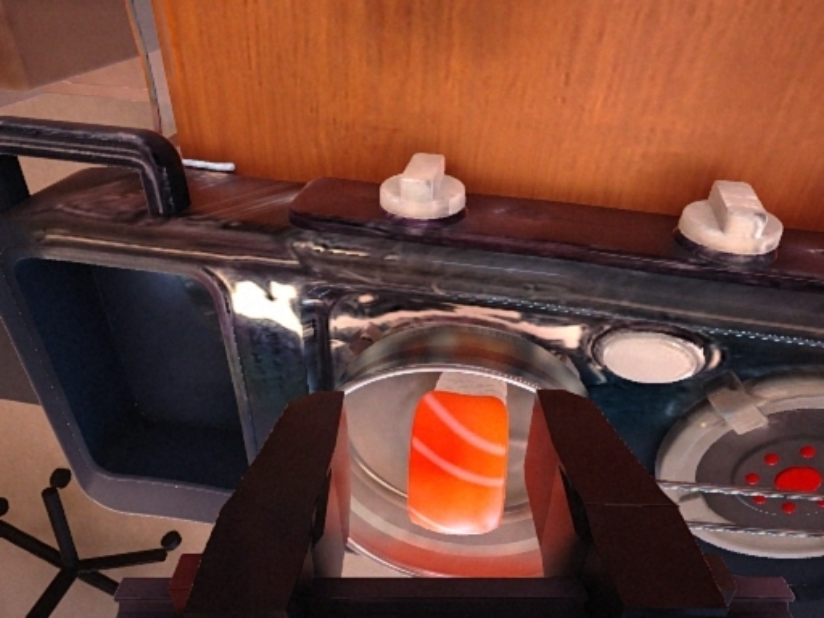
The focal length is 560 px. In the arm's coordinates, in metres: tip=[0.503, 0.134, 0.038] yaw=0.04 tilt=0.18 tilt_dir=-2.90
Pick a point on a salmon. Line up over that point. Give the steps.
Salmon: pixel (456, 424)
Spot straight below the gripper: (465, 293)
Error right in the image: about 0.001 m
Error up in the image: about -0.026 m
Image right, in the arm's axes = (cos(yaw), sin(yaw)) = (cos(0.04), sin(0.04)) = (0.999, 0.040)
Image up, in the arm's axes = (-sin(yaw), cos(yaw)) = (-0.040, 0.999)
Move = error right * image right + error up * image up = 0.001 * (0.999, 0.040) + (-0.026) * (-0.040, 0.999) = (0.002, -0.026) m
New position = tip + move = (0.503, 0.134) + (0.002, -0.026) = (0.505, 0.108) m
Distance to move = sqrt(0.002^2 + (-0.026)^2) = 0.026 m
Lined up already (within 0.02 m)? 0.026 >= 0.02, so no
